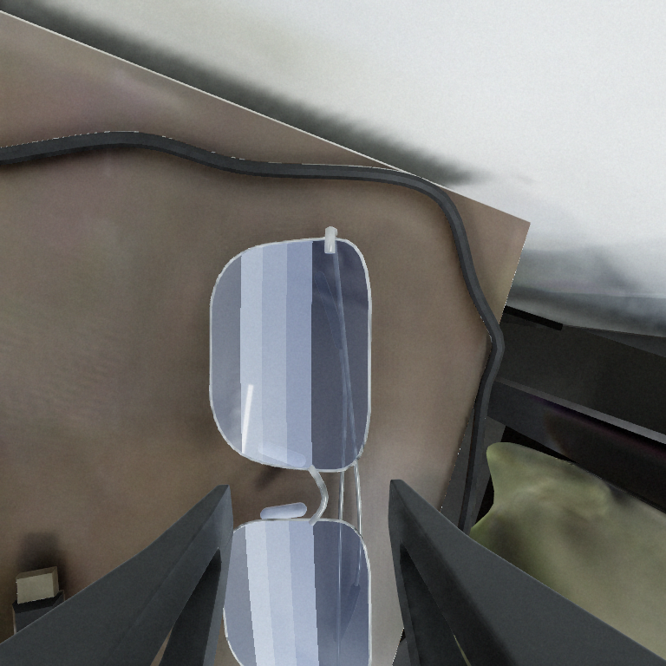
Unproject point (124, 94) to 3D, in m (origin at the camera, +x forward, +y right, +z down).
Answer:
(0.110, -0.052, -0.060)

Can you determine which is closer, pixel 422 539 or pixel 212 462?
pixel 422 539

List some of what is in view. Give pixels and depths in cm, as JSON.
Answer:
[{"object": "black charging cable", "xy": [35, 153], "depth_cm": 10.3}, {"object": "blue tinted glasses", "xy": [263, 408], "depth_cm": 11.4}]

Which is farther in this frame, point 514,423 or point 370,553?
point 514,423

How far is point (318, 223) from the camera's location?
0.124 meters

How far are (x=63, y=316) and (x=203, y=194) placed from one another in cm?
4.8

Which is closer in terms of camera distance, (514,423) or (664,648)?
(664,648)

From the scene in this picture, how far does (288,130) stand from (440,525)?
0.103 m

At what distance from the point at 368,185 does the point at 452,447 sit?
8.6 centimetres

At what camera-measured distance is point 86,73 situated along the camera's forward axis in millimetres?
108

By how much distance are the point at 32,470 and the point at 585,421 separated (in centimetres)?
22.6

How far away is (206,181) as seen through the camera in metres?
0.116

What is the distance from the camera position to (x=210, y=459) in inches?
4.92

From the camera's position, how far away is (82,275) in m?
0.112

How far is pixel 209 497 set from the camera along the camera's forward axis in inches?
3.85

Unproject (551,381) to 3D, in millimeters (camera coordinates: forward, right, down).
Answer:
(668, 333, 73)

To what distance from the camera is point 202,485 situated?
0.125 meters

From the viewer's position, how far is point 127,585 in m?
0.063
